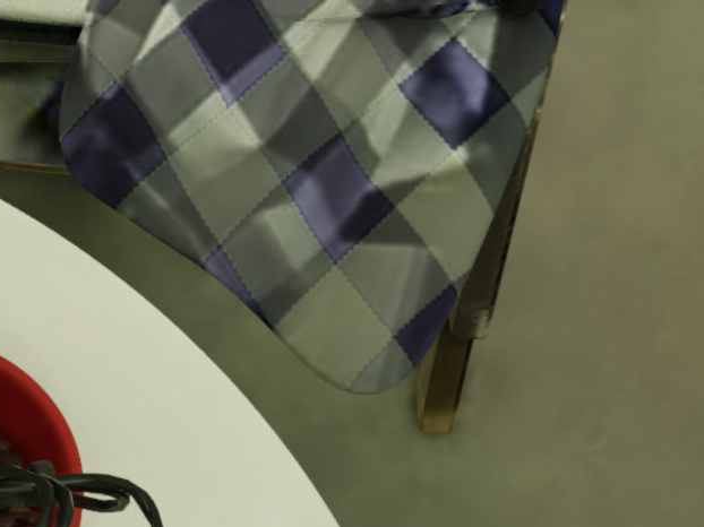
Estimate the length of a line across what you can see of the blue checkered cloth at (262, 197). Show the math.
Physical size ~ 24.1 cm
Opposite edges: (96, 197), (501, 197)
Size in the image = 501 - 96 = 405 px
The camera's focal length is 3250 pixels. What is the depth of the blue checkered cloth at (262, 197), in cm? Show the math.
Distance from the camera = focal length * physical size / size in the image = 3250 * 24.1 / 405 = 193.4 cm
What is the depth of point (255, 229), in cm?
190.0
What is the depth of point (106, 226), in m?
2.55
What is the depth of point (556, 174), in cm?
260.6
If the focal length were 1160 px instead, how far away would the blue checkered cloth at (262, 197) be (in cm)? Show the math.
Distance from the camera = focal length * physical size / size in the image = 1160 * 24.1 / 405 = 69.0 cm
